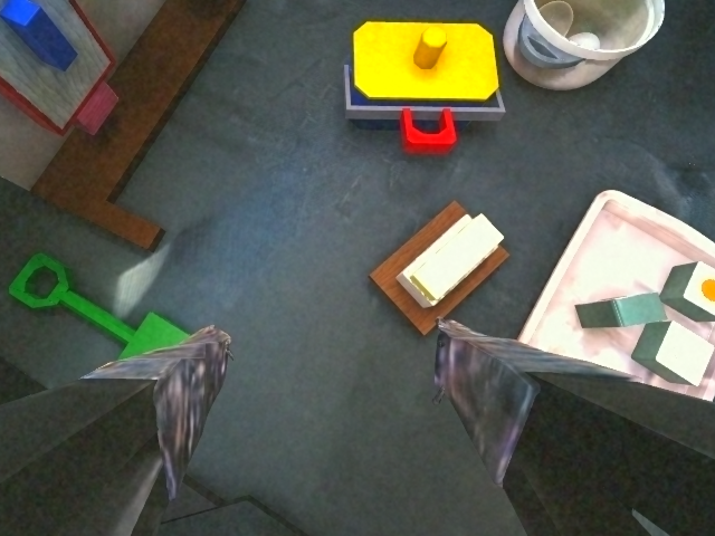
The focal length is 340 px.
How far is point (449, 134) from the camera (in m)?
0.27
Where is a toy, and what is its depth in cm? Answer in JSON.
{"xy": [381, 116], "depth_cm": 28.9}
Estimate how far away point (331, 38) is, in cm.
34.7
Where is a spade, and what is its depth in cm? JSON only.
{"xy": [156, 328], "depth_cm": 27.2}
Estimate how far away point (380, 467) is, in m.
0.26
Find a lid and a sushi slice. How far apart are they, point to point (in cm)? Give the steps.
Lid: pixel (393, 66), depth ≈ 28.6 cm
Sushi slice: pixel (703, 300), depth ≈ 27.1 cm
Gap in the image plane ≈ 31.6 cm
Depth gap = 28.6 - 27.1 = 1.5 cm
Distance = √(gap in the image plane² + depth gap²) = √(31.6² + 1.5²) = 31.6 cm
